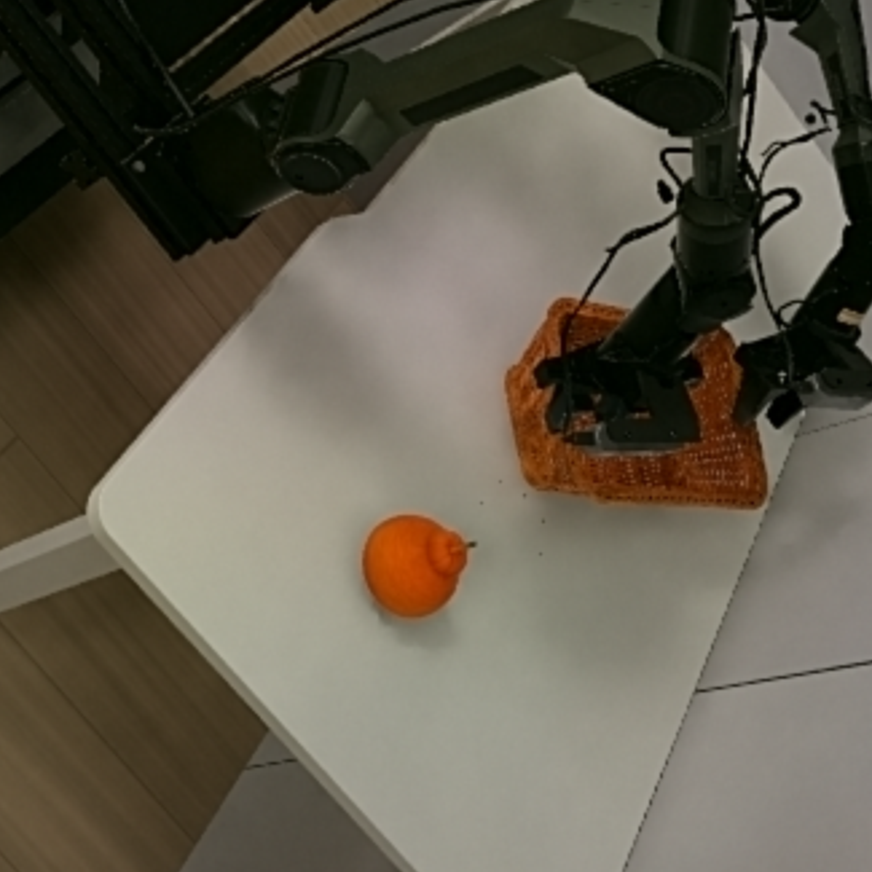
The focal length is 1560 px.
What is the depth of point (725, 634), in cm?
160.9
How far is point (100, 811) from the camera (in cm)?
190.8
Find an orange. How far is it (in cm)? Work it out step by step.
Position in the image: (409, 583)
Edges: (388, 611), (433, 520)
Size in pixels = √((433 - 388)² + (611 - 520)²) = 102 px
True size ≈ 8.3 cm
Depth = focal length × true size / size in pixels = 1560 × 8.3 / 102 = 126.9 cm
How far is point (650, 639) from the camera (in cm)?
153.9
